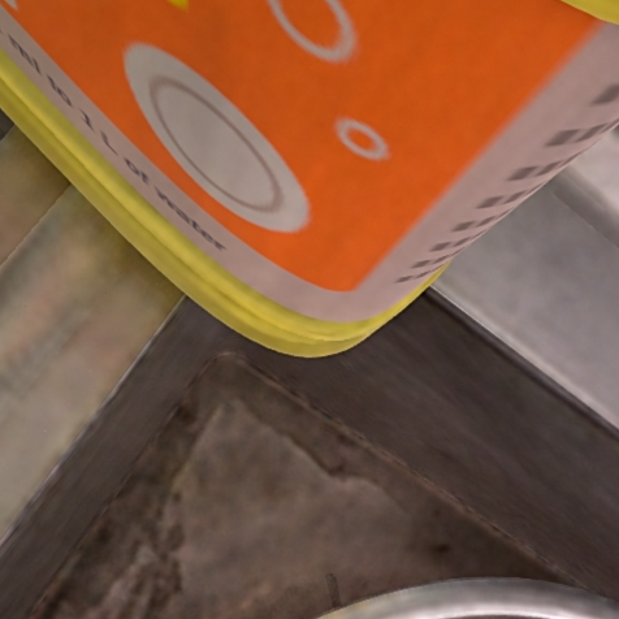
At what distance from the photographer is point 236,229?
0.437ft

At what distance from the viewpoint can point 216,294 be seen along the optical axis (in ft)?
0.55

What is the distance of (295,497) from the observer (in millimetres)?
402

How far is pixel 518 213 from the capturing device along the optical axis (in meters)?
0.22

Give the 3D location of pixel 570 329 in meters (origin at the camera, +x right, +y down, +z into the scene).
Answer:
(0.078, 0.006, 0.216)

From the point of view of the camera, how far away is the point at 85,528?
37.2 centimetres

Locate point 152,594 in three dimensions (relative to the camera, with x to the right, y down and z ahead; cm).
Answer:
(-8.0, 14.7, 37.8)

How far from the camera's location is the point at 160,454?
395mm

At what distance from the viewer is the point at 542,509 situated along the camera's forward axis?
33.1cm

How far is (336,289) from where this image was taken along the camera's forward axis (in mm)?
135

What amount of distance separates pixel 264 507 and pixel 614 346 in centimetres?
23.7

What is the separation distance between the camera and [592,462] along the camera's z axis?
245 millimetres

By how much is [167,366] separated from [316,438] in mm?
167

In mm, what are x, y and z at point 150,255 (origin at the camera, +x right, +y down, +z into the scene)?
(-35, -11, 182)
